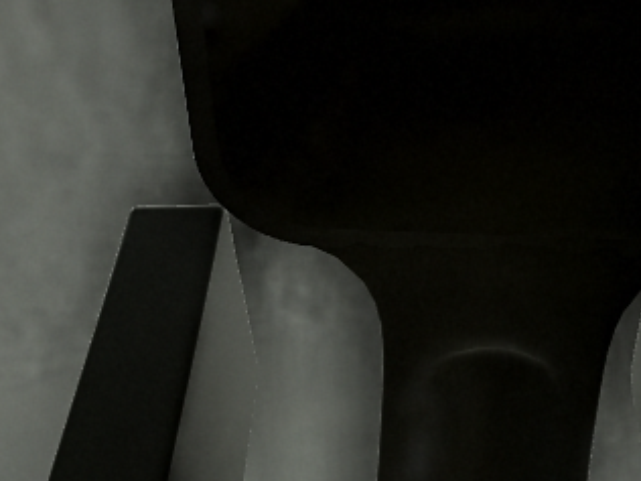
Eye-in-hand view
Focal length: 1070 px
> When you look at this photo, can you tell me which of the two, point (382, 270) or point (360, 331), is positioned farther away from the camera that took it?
Point (360, 331)
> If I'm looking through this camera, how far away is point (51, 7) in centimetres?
9.1 centimetres
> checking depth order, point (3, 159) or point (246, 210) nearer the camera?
Point (246, 210)
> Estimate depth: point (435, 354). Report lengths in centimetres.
8.2 centimetres
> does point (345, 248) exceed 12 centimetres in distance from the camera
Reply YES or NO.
NO
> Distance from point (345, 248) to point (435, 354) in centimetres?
1.3 centimetres
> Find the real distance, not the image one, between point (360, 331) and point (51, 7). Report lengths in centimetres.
4.1 centimetres
